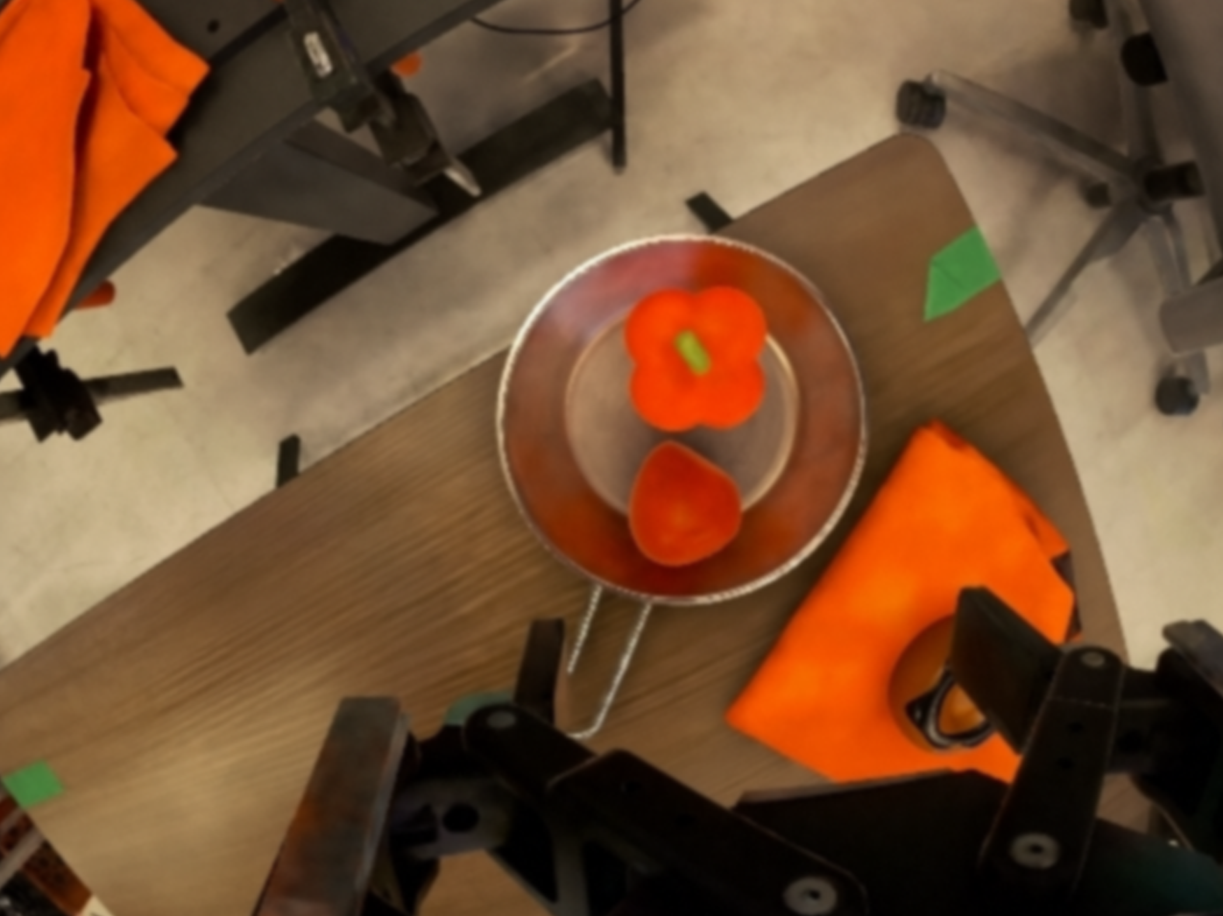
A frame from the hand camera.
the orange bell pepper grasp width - 4 cm.
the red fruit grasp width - 4 cm.
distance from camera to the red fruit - 25 cm.
